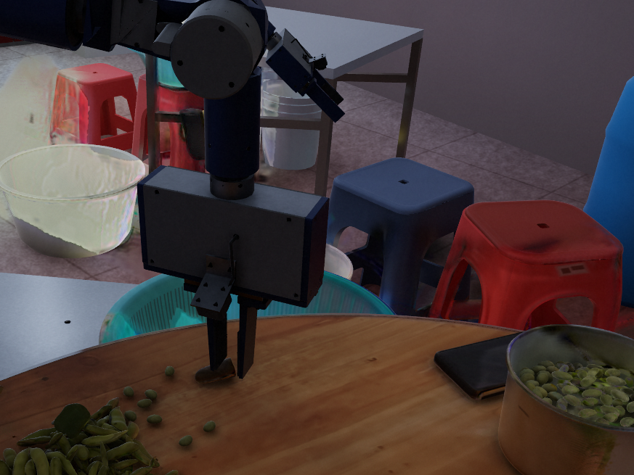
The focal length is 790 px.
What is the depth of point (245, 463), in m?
0.687
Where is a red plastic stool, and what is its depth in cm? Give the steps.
Location: (569, 244)
Endpoints: (448, 253), (622, 276)
Size in the image = √((622 − 448)² + (276 − 253)²) = 176 px
Real size ≈ 38.3 cm
Distance = focal length × real size / size in the image = 790 × 38.3 / 176 = 171.9 cm
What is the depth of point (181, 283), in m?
1.255
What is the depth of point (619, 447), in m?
0.624
